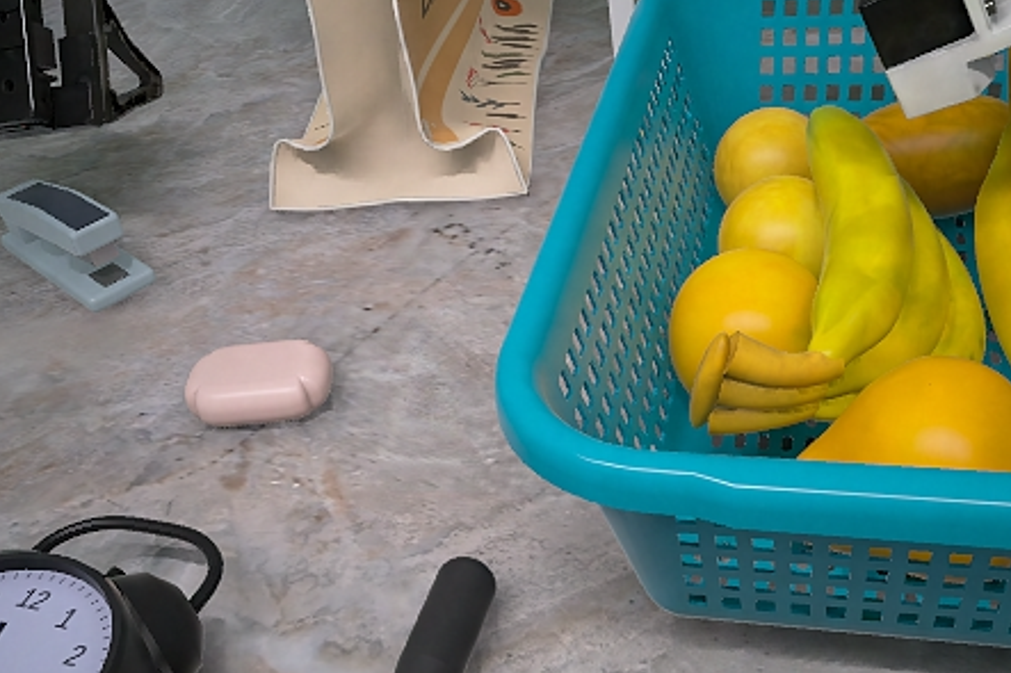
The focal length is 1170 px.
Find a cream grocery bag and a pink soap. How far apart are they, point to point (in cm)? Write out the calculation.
Cream grocery bag: pixel (459, 17), depth ≈ 69.6 cm
Pink soap: pixel (231, 388), depth ≈ 47.7 cm
Difference across the image ≈ 23.4 cm
Depth difference = 69.6 − 47.7 = 21.9 cm
Total distance = √(difference across the image² + depth difference²) = √(23.4² + 21.9²) = 32.0 cm
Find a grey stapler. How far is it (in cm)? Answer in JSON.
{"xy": [78, 229], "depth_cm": 54.8}
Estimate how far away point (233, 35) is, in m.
0.837
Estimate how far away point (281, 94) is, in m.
0.748
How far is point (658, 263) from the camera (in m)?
0.454
